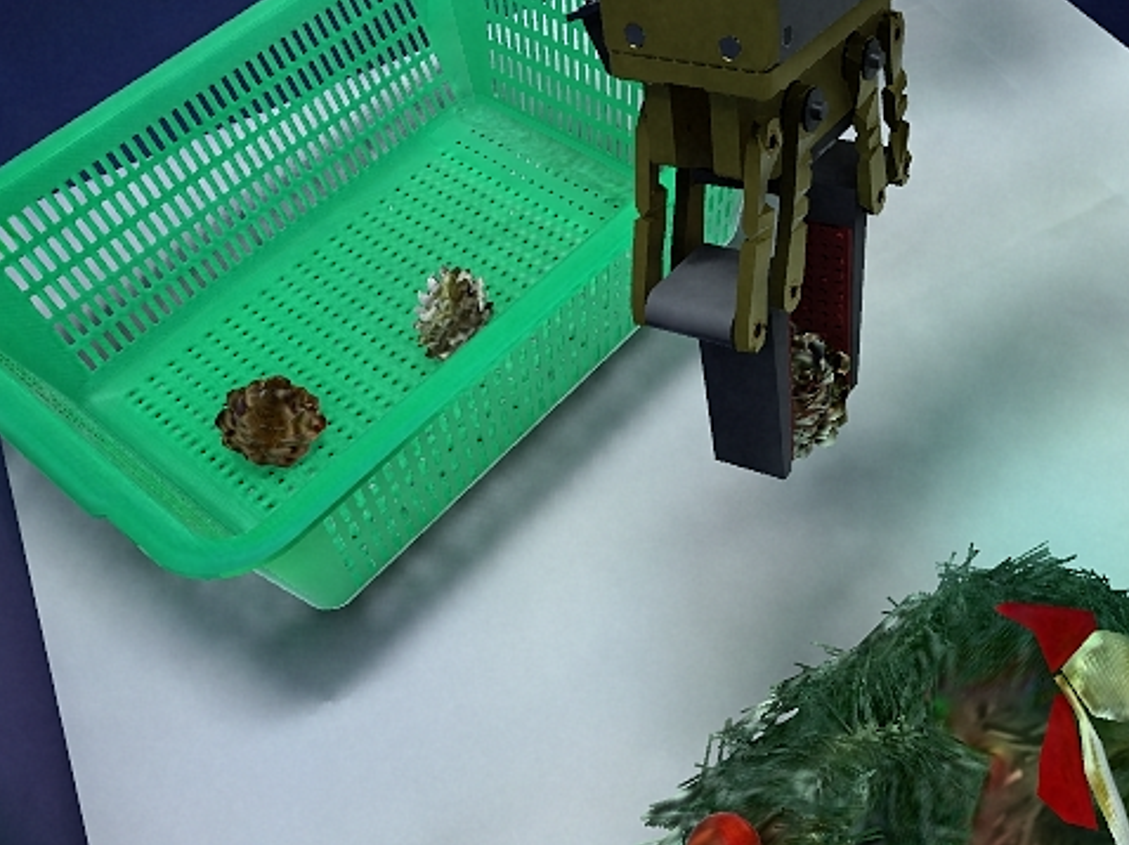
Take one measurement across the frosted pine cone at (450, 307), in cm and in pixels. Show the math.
True size ≈ 4.4 cm
Endpoints: (417, 341), (482, 276)
Apparent size = √((482 − 417)² + (341 − 276)²) = 92 px
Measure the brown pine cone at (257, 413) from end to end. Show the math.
True size ≈ 4.2 cm
Endpoints: (226, 396), (309, 443)
Apparent size = √((309 − 226)² + (443 − 396)²) = 95 px
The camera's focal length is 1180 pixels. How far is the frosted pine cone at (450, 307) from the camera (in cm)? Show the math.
Distance = focal length × true size / apparent size = 1180 × 4.4 / 92 = 56.4 cm
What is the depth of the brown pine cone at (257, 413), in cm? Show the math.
Distance = focal length × true size / apparent size = 1180 × 4.2 / 95 = 52.2 cm
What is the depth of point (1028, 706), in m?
0.397
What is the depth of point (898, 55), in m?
0.316
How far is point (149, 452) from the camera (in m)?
0.552
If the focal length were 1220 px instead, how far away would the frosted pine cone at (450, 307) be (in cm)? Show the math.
Distance = focal length × true size / apparent size = 1220 × 4.4 / 92 = 58.3 cm
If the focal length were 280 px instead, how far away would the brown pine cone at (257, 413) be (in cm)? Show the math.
Distance = focal length × true size / apparent size = 280 × 4.2 / 95 = 12.4 cm
